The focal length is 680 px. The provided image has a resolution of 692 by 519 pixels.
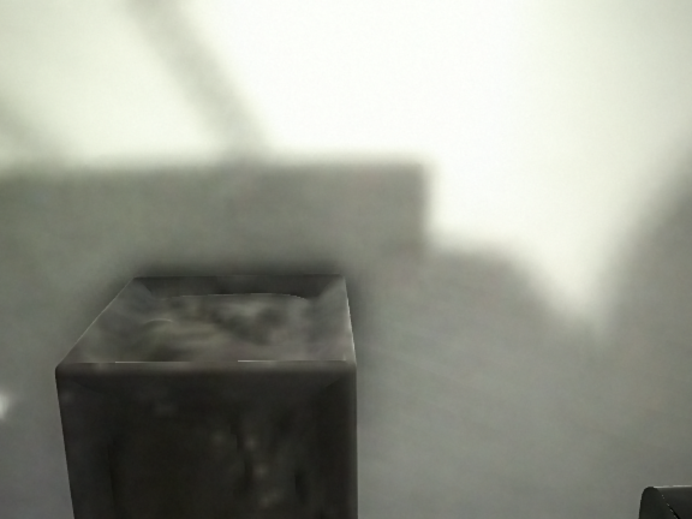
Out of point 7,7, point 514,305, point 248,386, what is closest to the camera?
point 248,386

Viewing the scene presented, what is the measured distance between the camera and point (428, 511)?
19.2 cm

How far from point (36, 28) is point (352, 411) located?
0.112 m

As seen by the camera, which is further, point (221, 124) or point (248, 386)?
point (221, 124)

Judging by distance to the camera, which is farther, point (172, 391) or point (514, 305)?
point (514, 305)

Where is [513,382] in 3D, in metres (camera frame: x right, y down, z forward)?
(0.044, 0.032, 0.182)

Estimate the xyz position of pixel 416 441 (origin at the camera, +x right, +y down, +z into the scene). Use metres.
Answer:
(0.019, 0.049, 0.186)

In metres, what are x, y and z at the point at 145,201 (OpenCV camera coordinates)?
(-0.049, -0.014, 0.165)

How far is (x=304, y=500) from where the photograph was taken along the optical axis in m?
0.128

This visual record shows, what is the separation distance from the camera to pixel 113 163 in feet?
0.531

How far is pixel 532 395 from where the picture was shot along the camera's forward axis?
0.601ft

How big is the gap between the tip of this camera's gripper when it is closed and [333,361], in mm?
24

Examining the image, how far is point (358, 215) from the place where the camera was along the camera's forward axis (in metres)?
0.168

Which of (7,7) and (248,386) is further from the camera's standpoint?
(7,7)

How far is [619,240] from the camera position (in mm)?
172

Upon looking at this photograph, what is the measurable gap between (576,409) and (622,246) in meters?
0.045

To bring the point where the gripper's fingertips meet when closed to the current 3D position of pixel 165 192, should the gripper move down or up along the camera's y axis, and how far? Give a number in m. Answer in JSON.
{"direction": "up", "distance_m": 0.050}

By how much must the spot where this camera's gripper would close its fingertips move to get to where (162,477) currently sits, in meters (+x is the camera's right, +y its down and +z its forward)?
(-0.028, 0.006, 0.023)

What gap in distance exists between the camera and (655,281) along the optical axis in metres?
0.175

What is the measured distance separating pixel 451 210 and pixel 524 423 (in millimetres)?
62

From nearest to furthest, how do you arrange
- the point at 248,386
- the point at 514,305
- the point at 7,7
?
the point at 248,386 → the point at 7,7 → the point at 514,305

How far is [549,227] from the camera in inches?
6.71

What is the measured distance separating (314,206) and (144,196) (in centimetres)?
4.1

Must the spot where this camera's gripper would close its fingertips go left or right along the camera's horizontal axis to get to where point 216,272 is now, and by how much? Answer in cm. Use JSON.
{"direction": "left", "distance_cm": 2.7}

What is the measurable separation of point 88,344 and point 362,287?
0.230 feet

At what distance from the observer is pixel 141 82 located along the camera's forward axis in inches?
6.18

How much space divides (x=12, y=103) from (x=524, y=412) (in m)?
0.150
